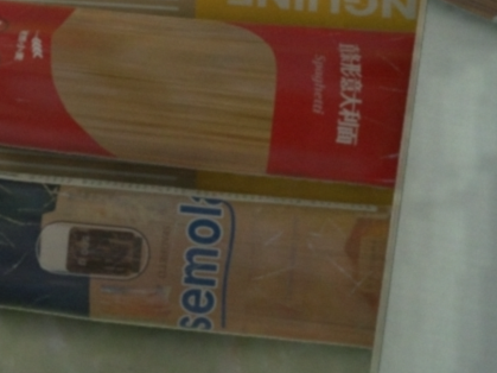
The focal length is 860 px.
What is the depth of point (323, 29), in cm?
44.3
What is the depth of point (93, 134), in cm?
41.7
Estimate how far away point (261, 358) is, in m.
0.43
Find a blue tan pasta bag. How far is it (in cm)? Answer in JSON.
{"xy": [329, 248], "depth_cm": 41.1}
